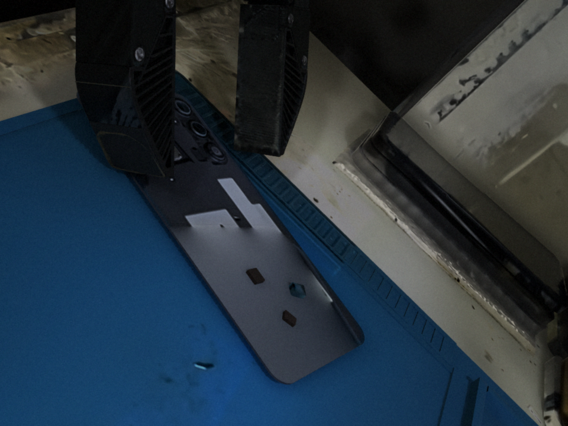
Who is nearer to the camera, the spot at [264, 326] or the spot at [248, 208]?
The spot at [264, 326].
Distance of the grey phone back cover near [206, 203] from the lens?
Approx. 0.312 m.
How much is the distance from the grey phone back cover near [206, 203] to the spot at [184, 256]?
Approx. 0.035 m.
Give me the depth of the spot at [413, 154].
Approx. 0.458 m.
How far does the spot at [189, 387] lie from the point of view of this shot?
Approx. 0.241 m.
